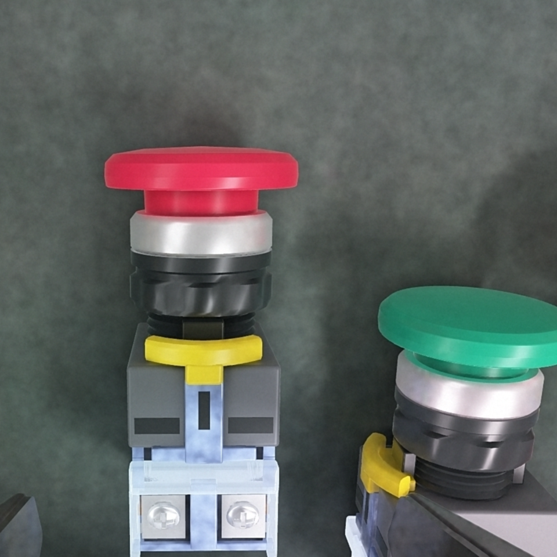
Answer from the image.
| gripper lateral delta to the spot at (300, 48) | right by 2.1 cm |
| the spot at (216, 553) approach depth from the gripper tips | 3.4 cm |
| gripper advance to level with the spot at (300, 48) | 9.5 cm |
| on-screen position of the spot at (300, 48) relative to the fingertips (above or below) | above |
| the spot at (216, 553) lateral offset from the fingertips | right by 0.3 cm |
